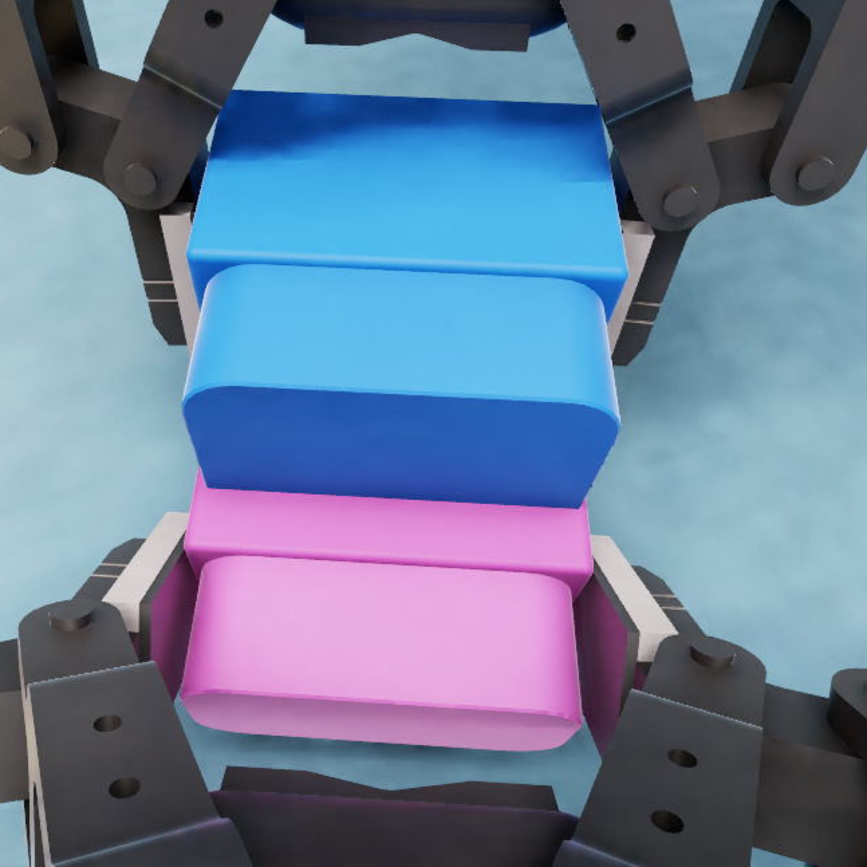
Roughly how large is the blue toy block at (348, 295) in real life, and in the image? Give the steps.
Actual size ≈ 6.1 cm
Opposite edges: (194, 289), (614, 308)
Size in the image = √((614 − 194)² + (308 − 289)²) = 420 px
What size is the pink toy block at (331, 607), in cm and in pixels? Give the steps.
Actual size ≈ 5.6 cm
Opposite edges: (196, 598), (573, 624)
Size in the image = √((573 − 196)² + (624 − 598)²) = 378 px
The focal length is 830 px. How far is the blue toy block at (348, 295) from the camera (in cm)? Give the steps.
Depth = focal length × actual size ÷ size in the image = 830 × 6.1 ÷ 420 = 12.1 cm
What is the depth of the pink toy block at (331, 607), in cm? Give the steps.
Depth = focal length × actual size ÷ size in the image = 830 × 5.6 ÷ 378 = 12.3 cm
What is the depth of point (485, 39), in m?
0.115
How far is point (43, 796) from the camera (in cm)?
6.4
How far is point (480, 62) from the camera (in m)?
0.276
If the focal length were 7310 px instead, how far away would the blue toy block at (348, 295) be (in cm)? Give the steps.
Depth = focal length × actual size ÷ size in the image = 7310 × 6.1 ÷ 420 = 106.2 cm
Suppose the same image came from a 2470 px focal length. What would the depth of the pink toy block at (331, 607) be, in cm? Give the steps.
Depth = focal length × actual size ÷ size in the image = 2470 × 5.6 ÷ 378 = 36.6 cm
